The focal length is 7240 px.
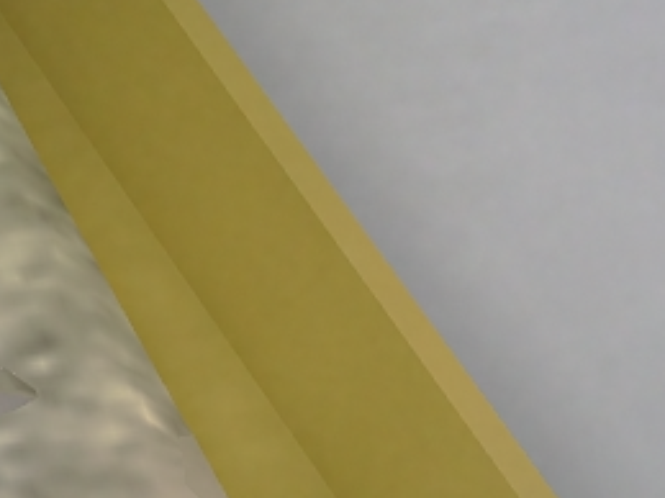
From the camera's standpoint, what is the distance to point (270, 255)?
1.859ft

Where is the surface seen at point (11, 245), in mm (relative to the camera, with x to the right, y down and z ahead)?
(-25, 0, 573)

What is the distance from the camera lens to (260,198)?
0.568 meters

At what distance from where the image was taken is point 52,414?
0.558 metres

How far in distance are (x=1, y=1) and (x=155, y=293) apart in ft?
0.121

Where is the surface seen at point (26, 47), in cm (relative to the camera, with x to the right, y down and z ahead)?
(-2.5, -1.7, 59.5)

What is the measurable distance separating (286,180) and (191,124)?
0.045 feet

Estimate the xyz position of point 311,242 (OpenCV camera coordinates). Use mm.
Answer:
(-2, 0, 563)

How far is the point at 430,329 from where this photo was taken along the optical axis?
55.3 cm

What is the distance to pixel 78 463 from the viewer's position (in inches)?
21.82

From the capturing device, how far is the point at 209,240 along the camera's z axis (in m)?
0.573

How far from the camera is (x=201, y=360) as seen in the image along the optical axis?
569 mm

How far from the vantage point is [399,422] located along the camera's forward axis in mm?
552

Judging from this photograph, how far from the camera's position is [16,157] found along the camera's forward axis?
58.2 cm
